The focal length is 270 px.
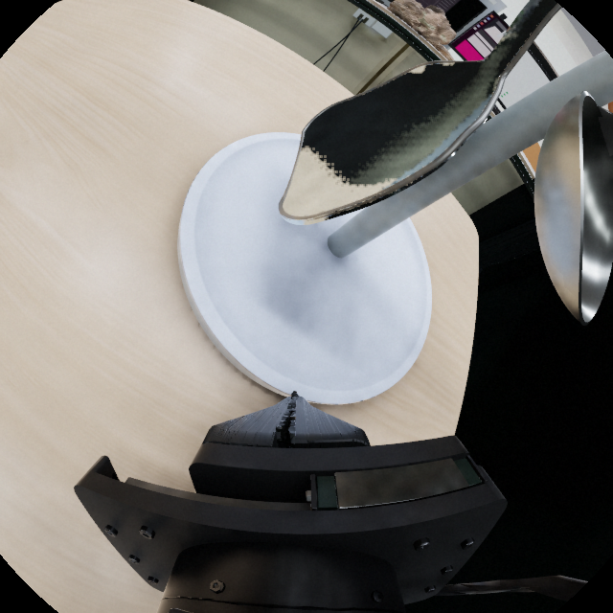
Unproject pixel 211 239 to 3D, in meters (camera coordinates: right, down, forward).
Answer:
(-0.052, -0.036, 0.139)

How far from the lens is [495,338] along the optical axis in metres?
1.094

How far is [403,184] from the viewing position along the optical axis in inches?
2.84

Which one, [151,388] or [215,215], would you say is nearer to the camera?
[151,388]

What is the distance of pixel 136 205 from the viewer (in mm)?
129

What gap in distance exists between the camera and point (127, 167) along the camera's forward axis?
13.0 centimetres

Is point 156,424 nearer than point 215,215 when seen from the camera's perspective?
Yes

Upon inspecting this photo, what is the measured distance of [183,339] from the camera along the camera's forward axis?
5.08 inches

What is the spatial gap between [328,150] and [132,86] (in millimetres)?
187

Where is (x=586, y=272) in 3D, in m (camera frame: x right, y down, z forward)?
(0.103, -0.013, 0.061)

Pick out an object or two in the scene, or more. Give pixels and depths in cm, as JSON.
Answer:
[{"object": "metal utensil", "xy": [348, 136], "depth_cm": 11.3}]

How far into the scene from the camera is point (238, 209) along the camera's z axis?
0.152m

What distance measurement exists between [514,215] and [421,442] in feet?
3.907

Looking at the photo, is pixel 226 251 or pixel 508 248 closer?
pixel 226 251

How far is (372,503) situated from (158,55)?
345 mm

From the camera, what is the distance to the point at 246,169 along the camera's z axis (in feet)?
0.530

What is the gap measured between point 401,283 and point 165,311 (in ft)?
0.565

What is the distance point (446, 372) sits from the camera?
233 mm
